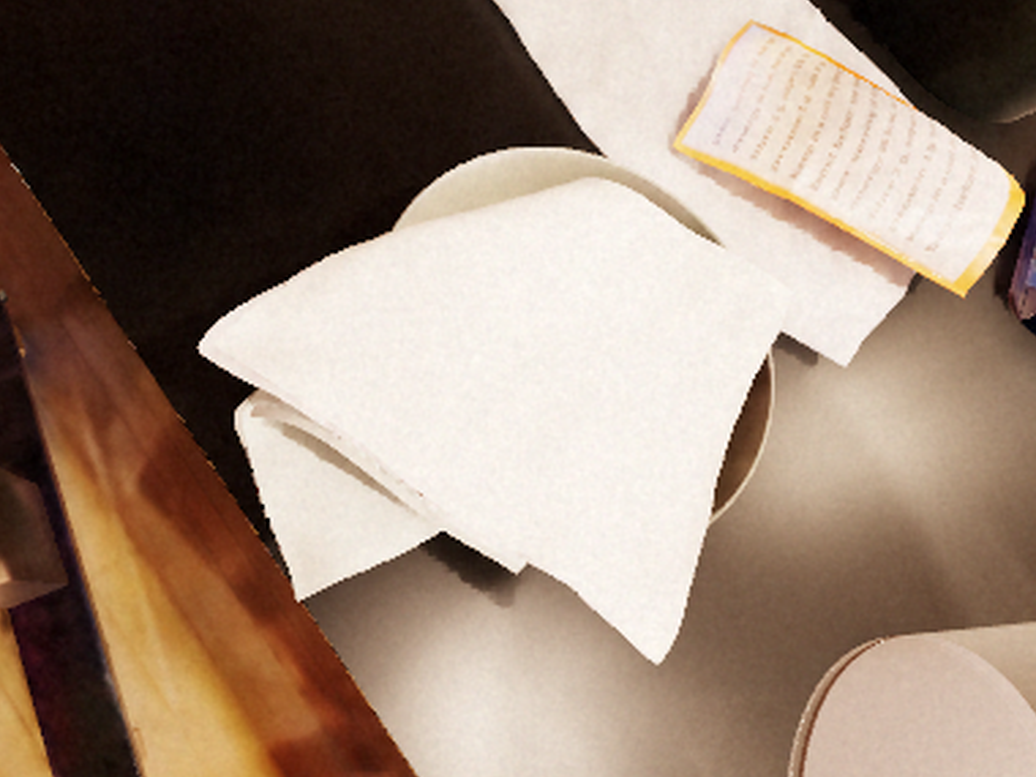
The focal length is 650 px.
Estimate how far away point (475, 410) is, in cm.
19.7
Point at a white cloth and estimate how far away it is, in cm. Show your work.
Location: (516, 404)
Opposite edges: (199, 347), (730, 437)
Apparent size = √((730 - 199)² + (437 - 347)²) = 539 px
Actual size ≈ 18.5 cm
Depth = focal length · actual size / apparent size = 650 · 18.5 / 539 = 22.3 cm
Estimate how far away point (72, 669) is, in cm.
73.8
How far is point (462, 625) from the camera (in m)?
0.256
